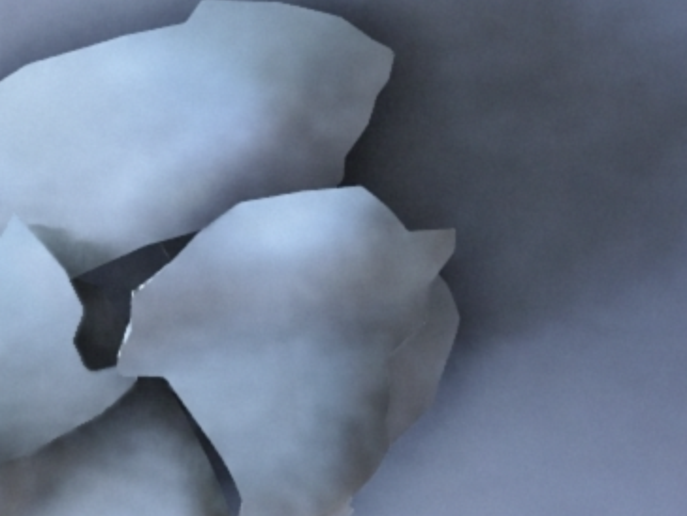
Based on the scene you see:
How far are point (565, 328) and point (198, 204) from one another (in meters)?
0.04

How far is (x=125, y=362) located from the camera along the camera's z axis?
6.5 cm

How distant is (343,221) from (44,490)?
36 mm

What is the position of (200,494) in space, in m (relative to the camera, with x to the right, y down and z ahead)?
(-0.009, 0.015, 0.077)

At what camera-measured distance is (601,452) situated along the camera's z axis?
0.10m

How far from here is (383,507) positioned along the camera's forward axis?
10.1cm

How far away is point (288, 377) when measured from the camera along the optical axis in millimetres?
63

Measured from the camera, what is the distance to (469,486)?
10.0 centimetres

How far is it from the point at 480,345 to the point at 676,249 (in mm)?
16

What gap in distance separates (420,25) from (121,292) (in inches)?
1.16

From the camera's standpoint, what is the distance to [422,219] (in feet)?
0.30

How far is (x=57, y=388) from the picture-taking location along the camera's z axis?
68mm

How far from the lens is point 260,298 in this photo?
0.06 metres

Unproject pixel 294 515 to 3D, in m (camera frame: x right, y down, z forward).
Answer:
(-0.003, 0.014, 0.069)

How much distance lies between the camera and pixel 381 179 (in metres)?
0.09

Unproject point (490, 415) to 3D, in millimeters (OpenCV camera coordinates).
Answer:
(11, 12, 97)
